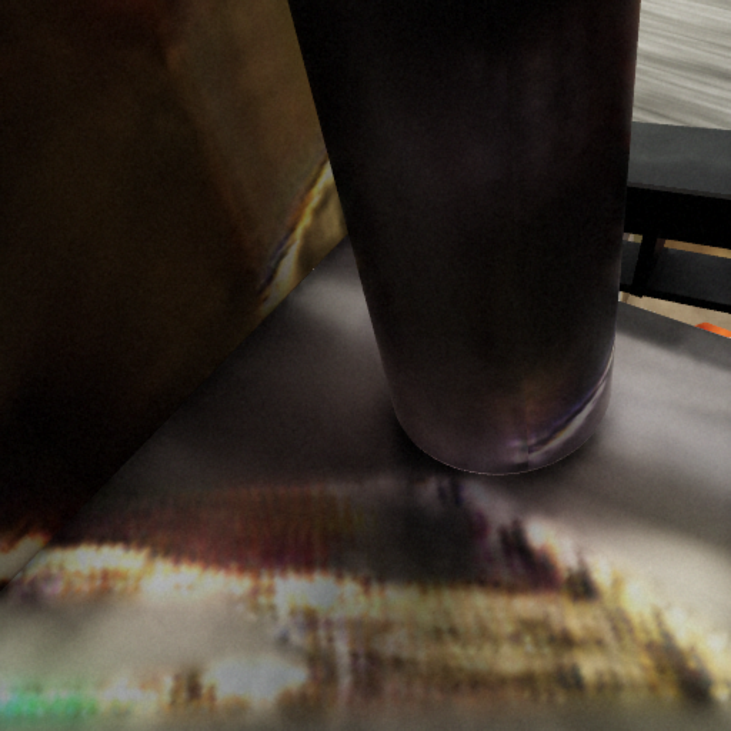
Question: How far is the black flask seen at (496, 230) from where the picture was taken? Round it.
Answer: 7 inches

Question: How far is the surface at (403, 500) from where the picture was taken? Round it.
Answer: 10 inches

Question: How far is the surface at (481, 510) from where the picture was taken? Round it.
Answer: 10 inches

Question: How far is the surface at (136, 229) from where the picture was taken? Round it.
Answer: 10 inches

Question: How far is the surface at (686, 130) from where the picture was taken? Round it.
Answer: 13 inches

Question: How far is the surface at (521, 202) from where the picture was taken? Round it.
Answer: 7 inches

Question: Can you tell if the surface at (102, 47) is closer to the camera than the surface at (62, 587)?
Answer: yes

Question: need distance the surface at (136, 229) to the black flask seen at (496, 230)
Round it.
Answer: 5 inches

